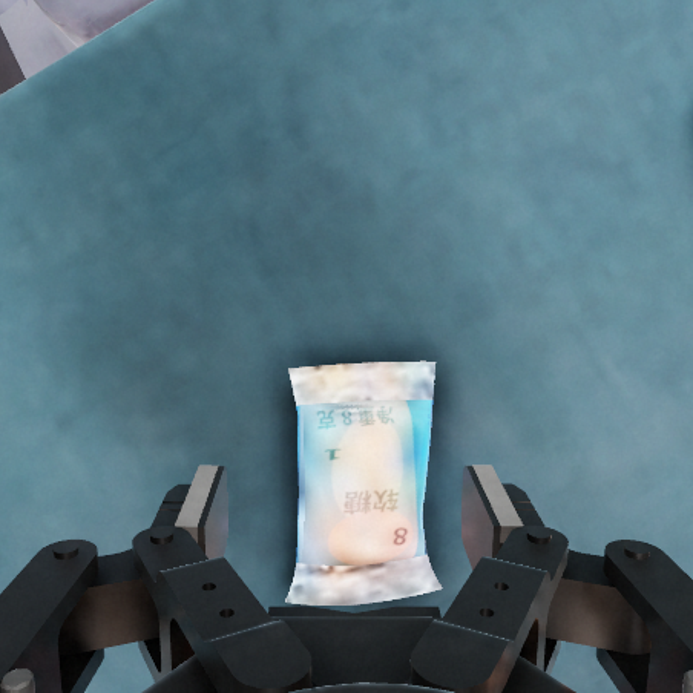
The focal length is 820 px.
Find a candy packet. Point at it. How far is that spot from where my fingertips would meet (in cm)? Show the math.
Where the fingertips would meet: at (345, 501), depth ≈ 21.5 cm
Candy packet: at (370, 463), depth ≈ 23.8 cm
Ahead = object depth − fingertip depth = 23.8 − 21.5 = 2.3 cm
Right of the fingertips ≈ 0.8 cm
Down from the fingertips ≈ -0.6 cm
Distance = √(ahead² + right² + down²) = √(2.3² + 0.8² + (-0.6)²) = 2.5 cm
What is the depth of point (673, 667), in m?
0.14
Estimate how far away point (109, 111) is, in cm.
25.0
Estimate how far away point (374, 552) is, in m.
0.24
